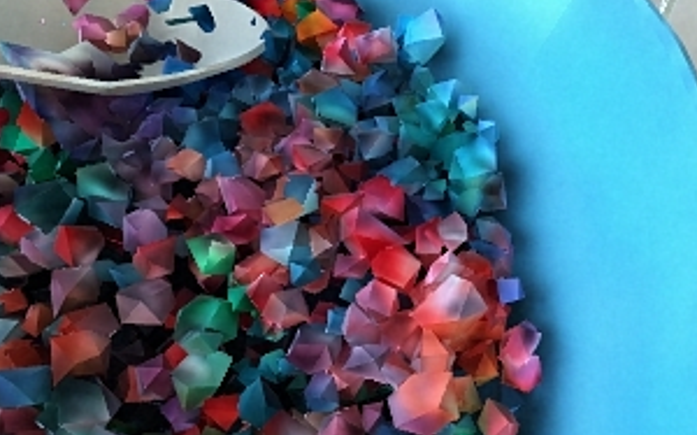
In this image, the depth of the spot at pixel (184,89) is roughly 9.0 cm.
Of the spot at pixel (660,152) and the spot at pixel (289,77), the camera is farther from the spot at pixel (289,77).
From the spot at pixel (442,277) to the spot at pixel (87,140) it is 5.7 cm.
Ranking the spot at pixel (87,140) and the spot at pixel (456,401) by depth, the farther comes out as the spot at pixel (87,140).
